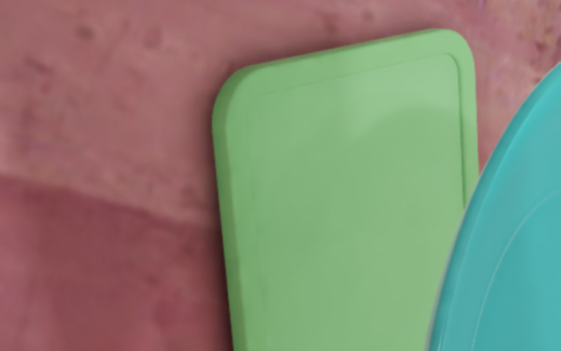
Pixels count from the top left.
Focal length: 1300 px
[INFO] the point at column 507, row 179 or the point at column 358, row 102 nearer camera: The point at column 507, row 179.
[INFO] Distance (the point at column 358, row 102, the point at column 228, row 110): 0.043 metres.
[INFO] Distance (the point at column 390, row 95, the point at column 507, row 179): 0.166 metres.
